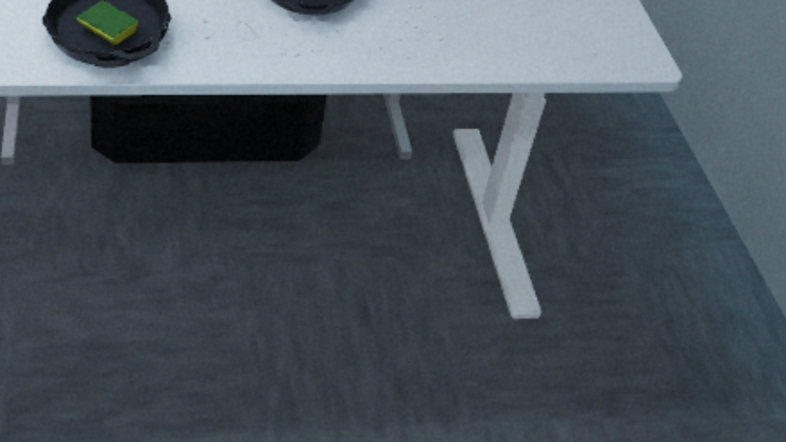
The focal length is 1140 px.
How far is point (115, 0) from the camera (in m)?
2.170
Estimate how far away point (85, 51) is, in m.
2.013
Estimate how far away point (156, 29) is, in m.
2.119
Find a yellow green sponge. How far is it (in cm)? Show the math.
Position in the image: (108, 25)
Opposite edges: (88, 10), (130, 34)
Span in the image = sqrt((130 - 88)**2 + (34 - 10)**2) = 48 px
Actual span ~ 9.3 cm
Depth = focal length * actual span / span in the image = 1140 * 9.3 / 48 = 220.9 cm
